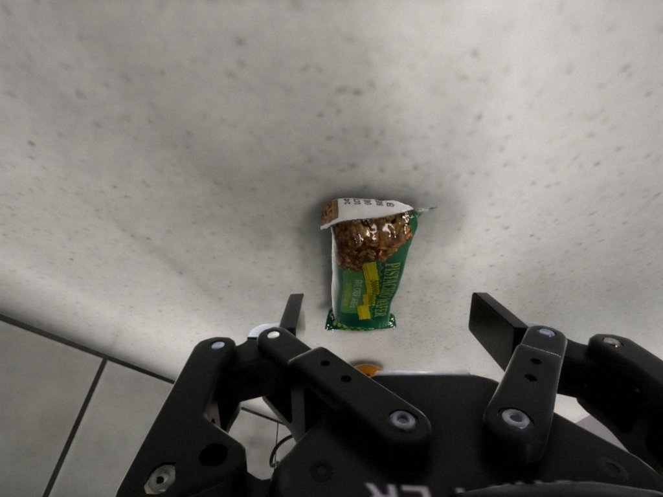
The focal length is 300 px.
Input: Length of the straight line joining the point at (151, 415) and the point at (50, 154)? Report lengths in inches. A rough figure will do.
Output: roughly 13 inches
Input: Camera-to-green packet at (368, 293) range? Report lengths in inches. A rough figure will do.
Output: roughly 7 inches
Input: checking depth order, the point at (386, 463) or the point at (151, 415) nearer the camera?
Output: the point at (386, 463)
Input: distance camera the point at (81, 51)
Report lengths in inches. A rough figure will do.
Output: roughly 4 inches
